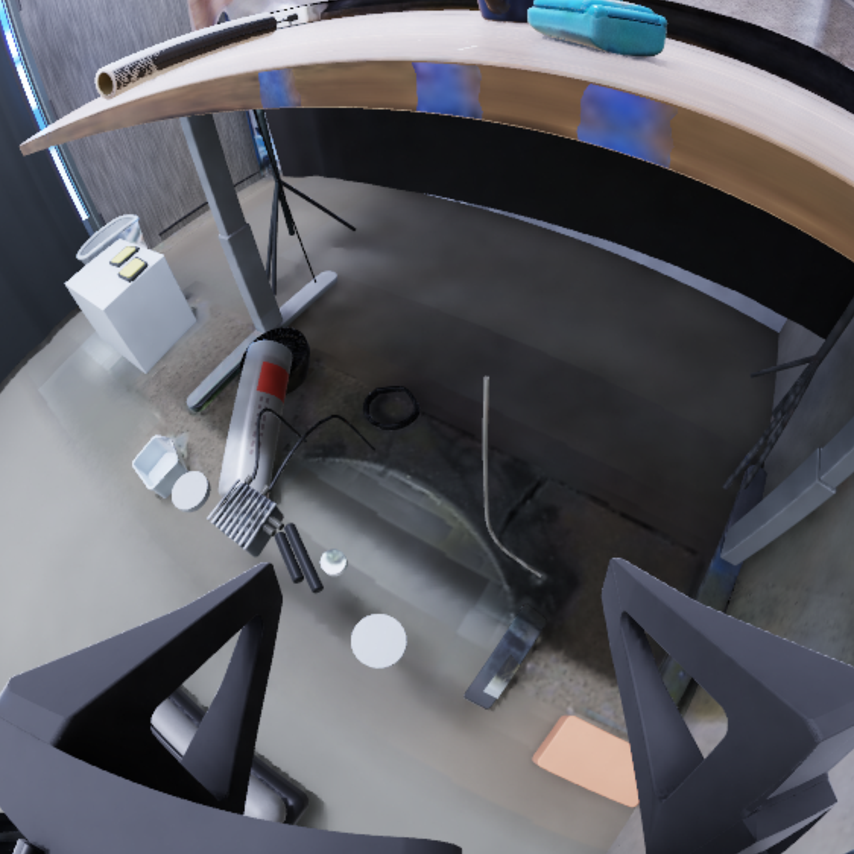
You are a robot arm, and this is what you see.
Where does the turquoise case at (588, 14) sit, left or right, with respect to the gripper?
right

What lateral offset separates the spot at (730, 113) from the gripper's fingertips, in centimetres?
9.5 to the right

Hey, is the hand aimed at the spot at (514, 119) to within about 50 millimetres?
no

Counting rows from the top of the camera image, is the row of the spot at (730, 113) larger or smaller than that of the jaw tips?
smaller

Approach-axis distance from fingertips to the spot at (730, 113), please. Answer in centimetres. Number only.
5.0

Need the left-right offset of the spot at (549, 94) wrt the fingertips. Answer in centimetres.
3.6 to the right

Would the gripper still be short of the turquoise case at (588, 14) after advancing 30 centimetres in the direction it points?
no

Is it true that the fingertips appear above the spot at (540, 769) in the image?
yes

